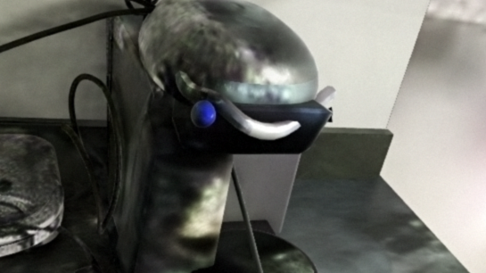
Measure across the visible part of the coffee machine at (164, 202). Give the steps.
Physical size ≈ 12.1 cm
Opposite edges: (126, 195), (222, 214)
Apparent size = √((222 - 126)² + (214 - 195)²) = 98 px
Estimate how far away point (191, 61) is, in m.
0.61
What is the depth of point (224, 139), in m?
0.62
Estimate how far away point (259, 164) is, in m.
0.79
